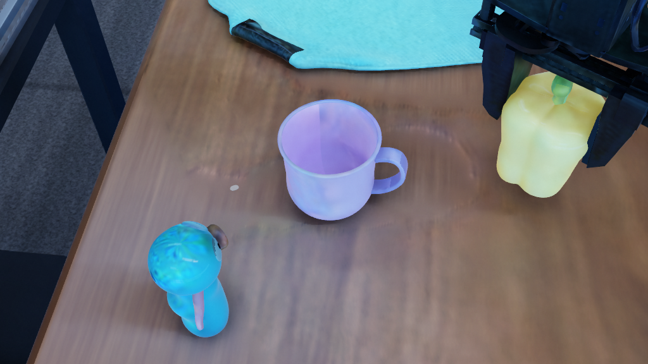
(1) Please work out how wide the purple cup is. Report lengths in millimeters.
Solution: 57 mm
